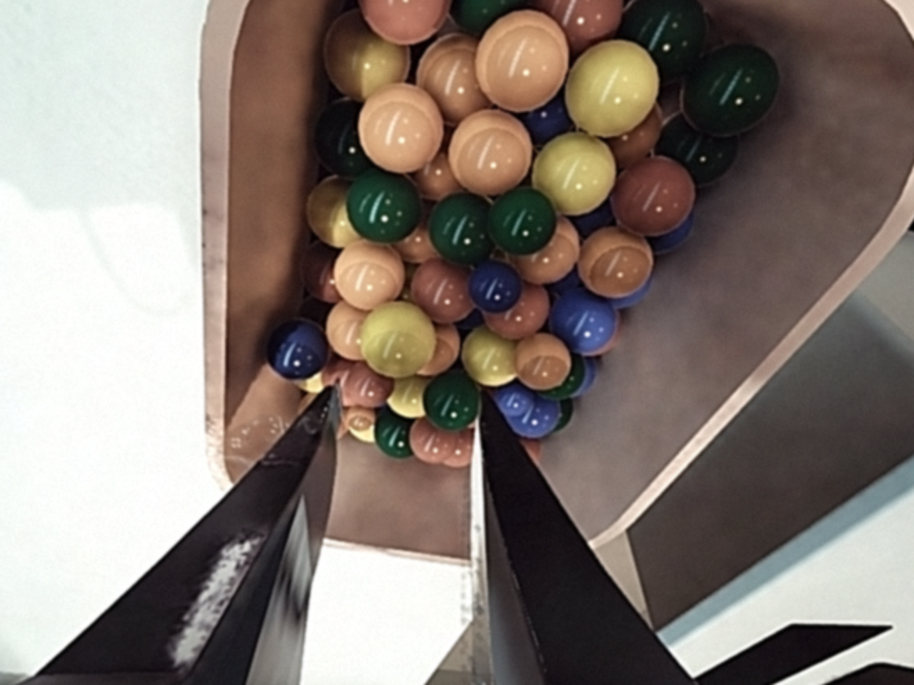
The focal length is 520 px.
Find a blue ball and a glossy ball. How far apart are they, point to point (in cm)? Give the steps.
Blue ball: at (310, 356), depth ≈ 13.2 cm
Glossy ball: at (621, 264), depth ≈ 11.9 cm
Difference across the image ≈ 7.7 cm
Depth difference = 13.2 - 11.9 = 1.3 cm
Straight-line distance = √(difference across the image² + depth difference²) = √(7.7² + 1.3²) = 7.8 cm
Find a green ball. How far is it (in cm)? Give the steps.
Pixel: (724, 102)
Opposite edges: (729, 43), (729, 135)
Apparent size = 135 - 43 = 92 px
Physical size ≈ 1.7 cm
Distance = focal length · physical size / apparent size = 520 · 1.7 / 92 = 9.6 cm
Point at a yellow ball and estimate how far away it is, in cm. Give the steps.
Pixel: (382, 338)
Opposite edges: (359, 339), (436, 339)
Apparent size = 436 - 359 = 77 px
Physical size ≈ 1.8 cm
Distance = focal length · physical size / apparent size = 520 · 1.8 / 77 = 12.2 cm
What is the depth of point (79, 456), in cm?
21.4
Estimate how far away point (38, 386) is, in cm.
18.9
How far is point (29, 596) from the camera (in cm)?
29.2
